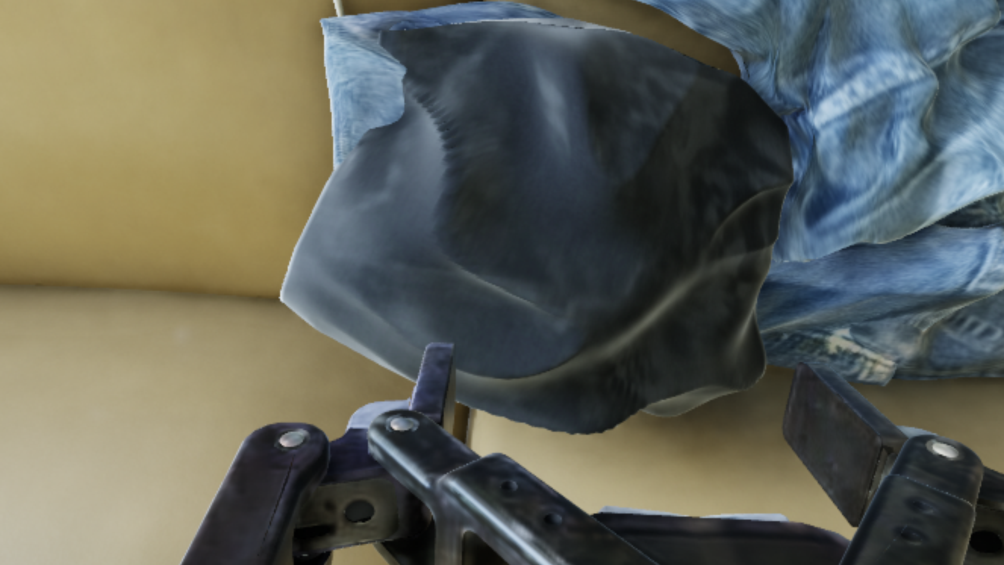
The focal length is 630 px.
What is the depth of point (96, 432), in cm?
30.6
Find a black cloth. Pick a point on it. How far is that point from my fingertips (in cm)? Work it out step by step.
Where the fingertips would meet: pixel (614, 362), depth: about 17.3 cm
Black cloth: pixel (503, 191), depth: about 23.5 cm
Forward = object depth - fingertip depth = 23.5 - 17.3 = 6.2 cm
Right of the fingertips: about -3.0 cm
Down from the fingertips: about -5.9 cm
Distance = sqrt(forward^2 + right^2 + down^2) = sqrt(6.2^2 + (-3.0)^2 + (-5.9)^2) = 9.1 cm
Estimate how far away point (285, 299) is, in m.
0.334
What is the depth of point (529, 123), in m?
0.245
